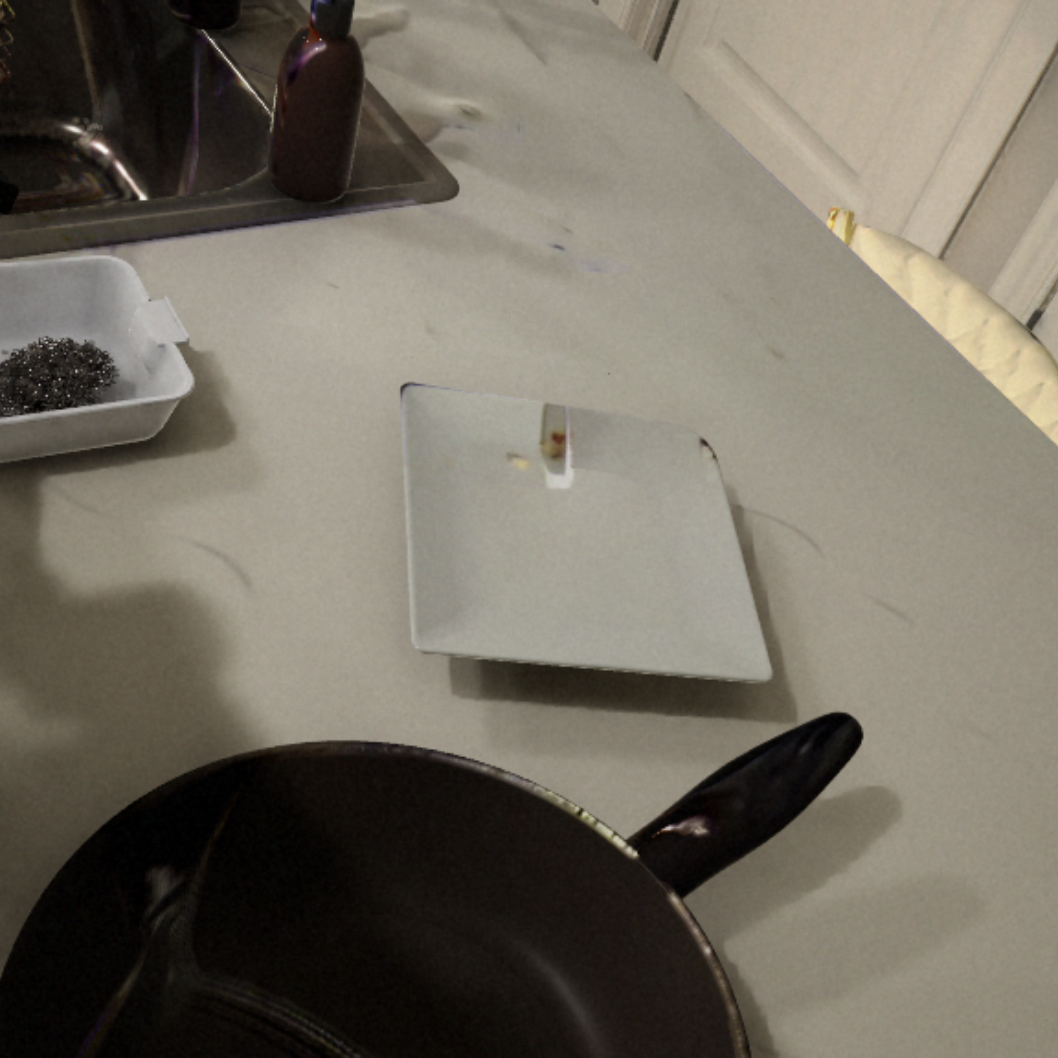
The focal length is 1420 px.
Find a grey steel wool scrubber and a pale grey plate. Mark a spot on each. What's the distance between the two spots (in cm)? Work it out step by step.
Grey steel wool scrubber: at (17, 377), depth ≈ 76.0 cm
Pale grey plate: at (586, 528), depth ≈ 80.6 cm
Offset in the image plane ≈ 31.3 cm
Depth offset = 80.6 - 76.0 = 4.6 cm
Distance = sqrt(offset in the image plane^2 + depth offset^2) = sqrt(31.3^2 + 4.6^2) = 31.6 cm
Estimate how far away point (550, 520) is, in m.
0.801
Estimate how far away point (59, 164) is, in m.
1.226
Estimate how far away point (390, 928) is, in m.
0.635
